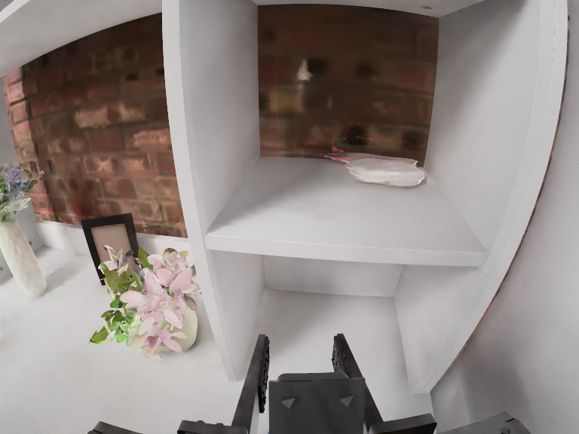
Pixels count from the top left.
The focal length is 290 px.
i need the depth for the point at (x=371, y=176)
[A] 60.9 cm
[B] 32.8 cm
B
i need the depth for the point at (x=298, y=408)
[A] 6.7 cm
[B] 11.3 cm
A
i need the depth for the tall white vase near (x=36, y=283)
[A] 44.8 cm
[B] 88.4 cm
A
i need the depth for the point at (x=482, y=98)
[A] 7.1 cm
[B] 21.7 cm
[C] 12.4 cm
B
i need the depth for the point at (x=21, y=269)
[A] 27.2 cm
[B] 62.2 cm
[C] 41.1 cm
C
